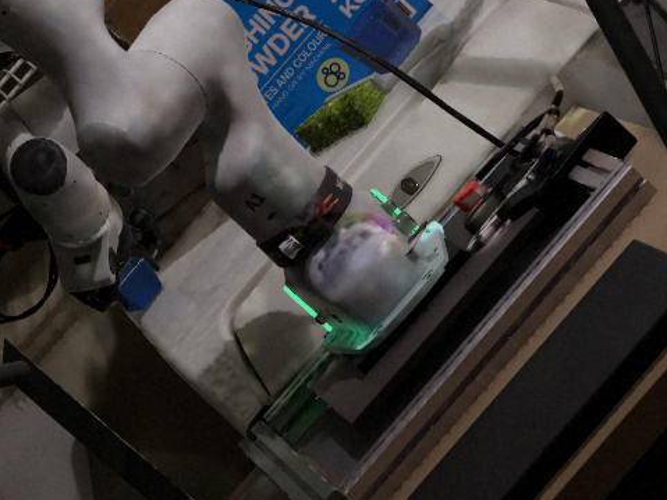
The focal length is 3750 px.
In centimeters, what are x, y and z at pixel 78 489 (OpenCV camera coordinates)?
(-34.9, 32.9, 514.4)

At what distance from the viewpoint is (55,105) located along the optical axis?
14.512 ft

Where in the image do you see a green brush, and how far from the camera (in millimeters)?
[329, 119], 4444 millimeters

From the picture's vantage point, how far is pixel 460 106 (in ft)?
14.142

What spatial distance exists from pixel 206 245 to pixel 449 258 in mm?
673

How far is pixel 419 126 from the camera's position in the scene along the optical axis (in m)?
4.326

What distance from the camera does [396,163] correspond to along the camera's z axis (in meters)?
4.317

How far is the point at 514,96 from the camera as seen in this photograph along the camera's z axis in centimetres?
427.7

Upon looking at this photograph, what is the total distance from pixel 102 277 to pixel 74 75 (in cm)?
49.2

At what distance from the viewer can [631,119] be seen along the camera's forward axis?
428.7 centimetres

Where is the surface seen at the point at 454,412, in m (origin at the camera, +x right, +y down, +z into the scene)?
(0.122, 0.164, 3.772)

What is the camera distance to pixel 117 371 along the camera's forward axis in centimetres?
514.2

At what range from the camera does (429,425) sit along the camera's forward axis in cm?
378.1
